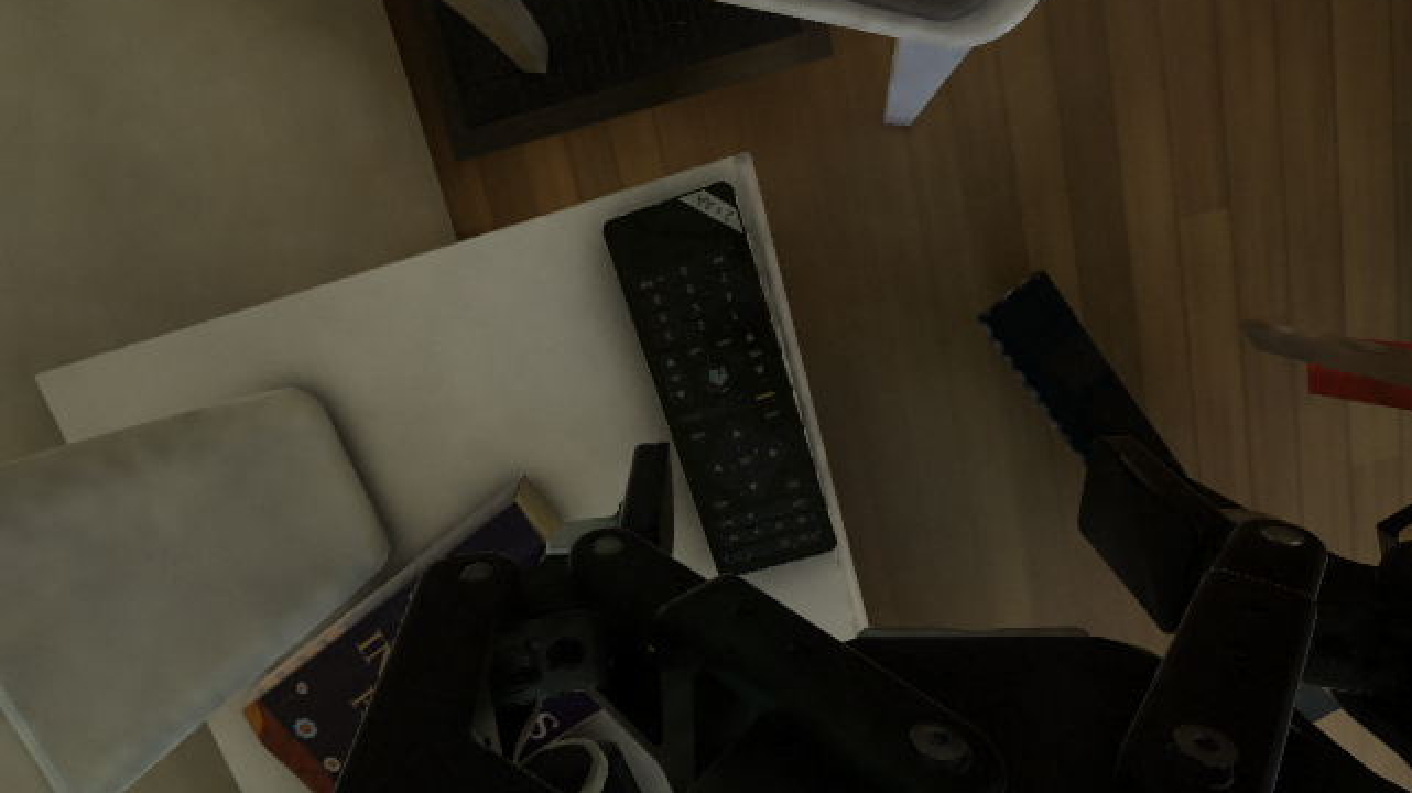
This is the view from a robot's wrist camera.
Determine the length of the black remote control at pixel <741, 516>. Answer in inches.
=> 6.2 in
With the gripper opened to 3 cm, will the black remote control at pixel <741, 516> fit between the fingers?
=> no
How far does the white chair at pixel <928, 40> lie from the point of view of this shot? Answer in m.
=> 0.449 m
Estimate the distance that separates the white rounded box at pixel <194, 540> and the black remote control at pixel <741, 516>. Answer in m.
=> 0.202 m
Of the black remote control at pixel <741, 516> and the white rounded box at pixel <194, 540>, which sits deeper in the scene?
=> the black remote control
